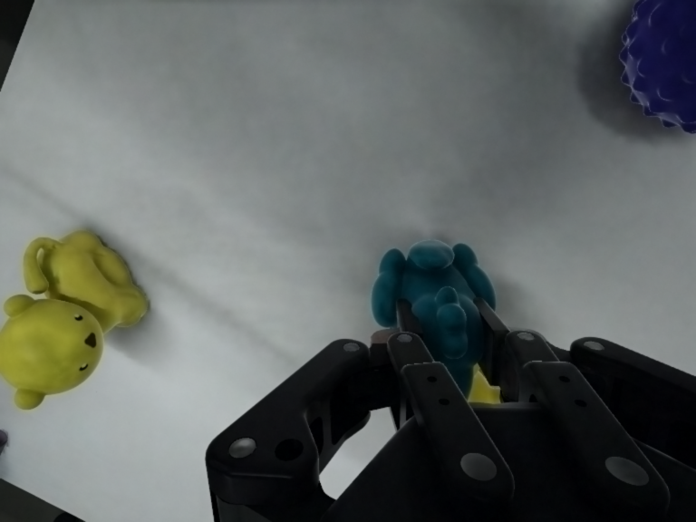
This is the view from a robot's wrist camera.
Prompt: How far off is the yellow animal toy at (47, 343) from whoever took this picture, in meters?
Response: 0.167

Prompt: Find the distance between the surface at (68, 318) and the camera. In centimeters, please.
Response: 17.7

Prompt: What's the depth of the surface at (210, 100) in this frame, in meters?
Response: 0.201

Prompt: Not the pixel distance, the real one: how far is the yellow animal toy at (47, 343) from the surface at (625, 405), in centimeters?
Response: 23.2

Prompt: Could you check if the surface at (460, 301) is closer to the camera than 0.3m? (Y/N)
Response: Y.

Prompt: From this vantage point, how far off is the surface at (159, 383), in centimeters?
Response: 25.5

